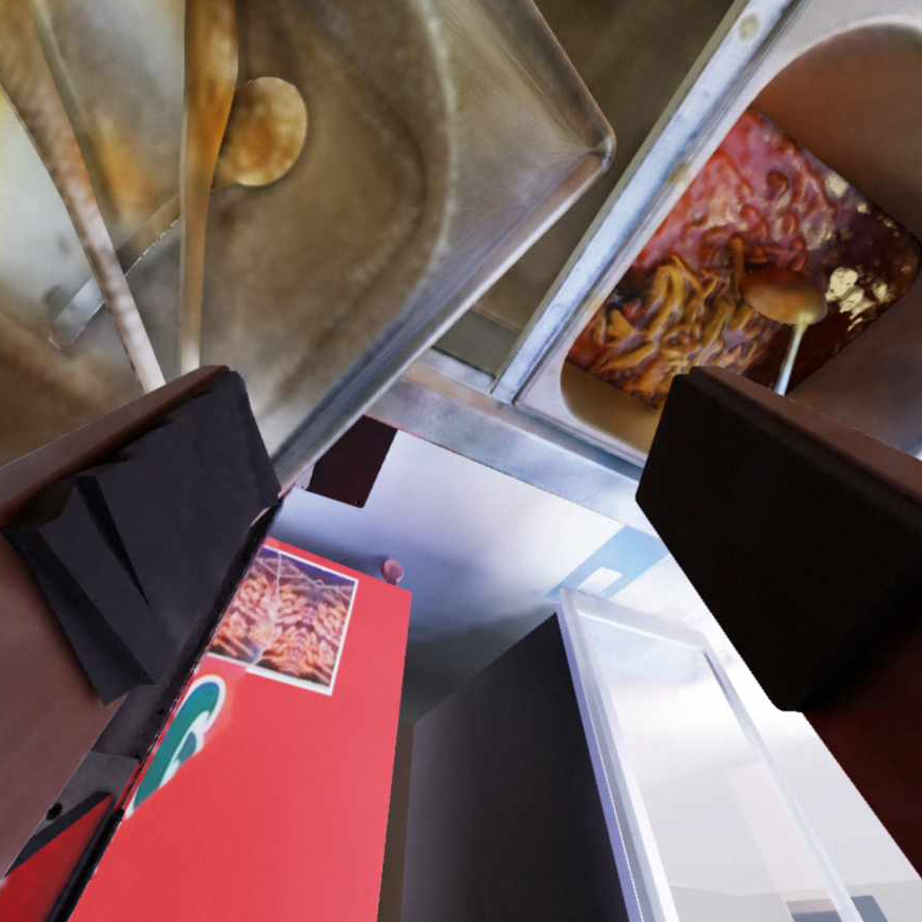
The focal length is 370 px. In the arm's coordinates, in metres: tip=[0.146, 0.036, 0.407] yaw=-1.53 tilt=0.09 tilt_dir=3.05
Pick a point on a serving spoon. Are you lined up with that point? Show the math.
Serving spoon: at (267, 103)
Going straight down, the gripper lands at: (453, 226)
Gap right in the image ≈ -0.097 m
Gap up in the image ≈ 0.071 m
Image right, in the arm's axes = (cos(yaw), sin(yaw)) = (cos(-1.53), sin(-1.53)) = (0.041, -0.999)
Image up, in the arm's axes = (-sin(yaw), cos(yaw)) = (0.999, 0.041)
Move = gap right × image right + gap up × image up = -0.097 × (0.041, -0.999) + 0.071 × (0.999, 0.041) = (0.067, 0.100) m
New position = tip + move = (0.146, 0.036) + (0.067, 0.100) = (0.213, 0.136) m
Length of the move = √(0.067² + 0.100²) = 0.120 m
Lined up (within 0.02 m)? 0.120 ≥ 0.02, so no
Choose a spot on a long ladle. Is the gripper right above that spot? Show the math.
Long ladle: at (786, 294)
Going straight down, the gripper lands at: (453, 226)
Gap right in the image ≈ 0.265 m
Gap up in the image ≈ -0.041 m
Image right, in the arm's axes = (cos(yaw), sin(yaw)) = (cos(-1.53), sin(-1.53)) = (0.041, -0.999)
Image up, in the arm's axes = (-sin(yaw), cos(yaw)) = (0.999, 0.041)
Move = gap right × image right + gap up × image up = 0.265 × (0.041, -0.999) + (-0.041) × (0.999, 0.041) = (-0.030, -0.266) m
New position = tip + move = (0.146, 0.036) + (-0.030, -0.266) = (0.116, -0.230) m
Length of the move = √((-0.030)² + (-0.266)²) = 0.268 m
Lined up (within 0.02 m)? 0.268 ≥ 0.02, so no
